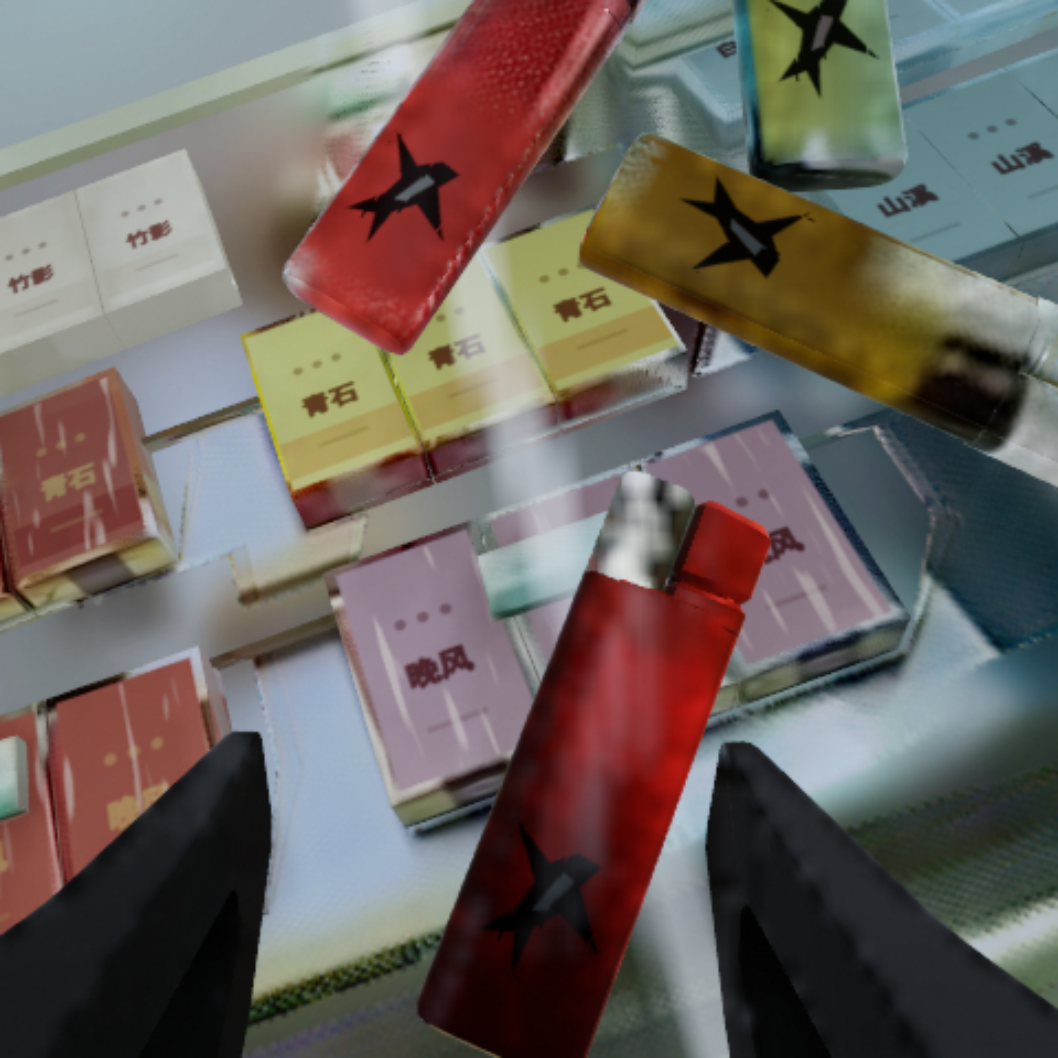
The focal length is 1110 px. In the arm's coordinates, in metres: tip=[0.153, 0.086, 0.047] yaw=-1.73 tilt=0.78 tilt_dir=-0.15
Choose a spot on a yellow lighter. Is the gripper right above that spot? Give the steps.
Yellow lighter: at (1039, 424)
Spot straight below the gripper: (491, 779)
Offset right in the image: about 0.076 m
Offset up in the image: about 0.051 m
Image right, in the arm's axes = (cos(yaw), sin(yaw)) = (cos(-1.73), sin(-1.73)) = (-0.159, -0.987)
Image up, in the arm's axes = (-sin(yaw), cos(yaw)) = (0.987, -0.159)
Move = offset right * image right + offset up * image up = 0.076 * (-0.159, -0.987) + 0.051 * (0.987, -0.159) = (0.038, -0.083) m
New position = tip + move = (0.153, 0.086) + (0.038, -0.083) = (0.191, 0.003) m
Distance to move = sqrt(0.038^2 + (-0.083)^2) = 0.091 m
Lined up (within 0.02 m)? 0.091 >= 0.02, so no
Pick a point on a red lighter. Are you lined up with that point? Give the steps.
Red lighter: at (560, 843)
Spot straight below the gripper: (491, 779)
Offset right in the image: about 0.009 m
Offset up in the image: about -0.008 m
Image right, in the arm's axes = (cos(yaw), sin(yaw)) = (cos(-1.73), sin(-1.73)) = (-0.159, -0.987)
Image up, in the arm's axes = (-sin(yaw), cos(yaw)) = (0.987, -0.159)
Move = offset right * image right + offset up * image up = 0.009 * (-0.159, -0.987) + (-0.008) * (0.987, -0.159) = (-0.009, -0.008) m
New position = tip + move = (0.153, 0.086) + (-0.009, -0.008) = (0.144, 0.078) m
Distance to move = sqrt((-0.009)^2 + (-0.008)^2) = 0.012 m
Lined up (within 0.02 m)? 0.012 < 0.02, so yes
